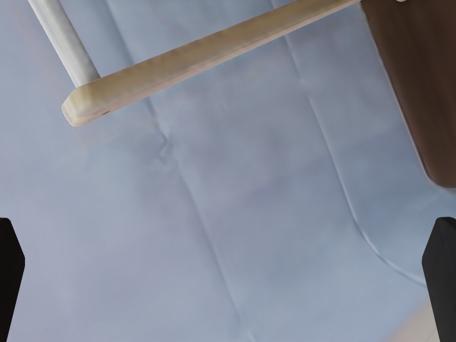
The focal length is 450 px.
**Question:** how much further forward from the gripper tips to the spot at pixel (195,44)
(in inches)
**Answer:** Around 6.4 in

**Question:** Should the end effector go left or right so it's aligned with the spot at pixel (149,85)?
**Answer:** Left

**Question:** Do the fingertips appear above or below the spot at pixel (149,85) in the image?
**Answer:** Below

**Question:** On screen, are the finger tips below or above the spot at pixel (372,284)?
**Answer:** Above

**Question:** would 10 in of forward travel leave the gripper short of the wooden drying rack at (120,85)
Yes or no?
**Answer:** No

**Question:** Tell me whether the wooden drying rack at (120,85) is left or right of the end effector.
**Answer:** Left

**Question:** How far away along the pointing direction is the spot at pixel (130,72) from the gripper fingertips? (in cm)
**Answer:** Around 13.3 cm

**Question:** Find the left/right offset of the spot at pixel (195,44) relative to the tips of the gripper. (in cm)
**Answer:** 1.6 cm to the left

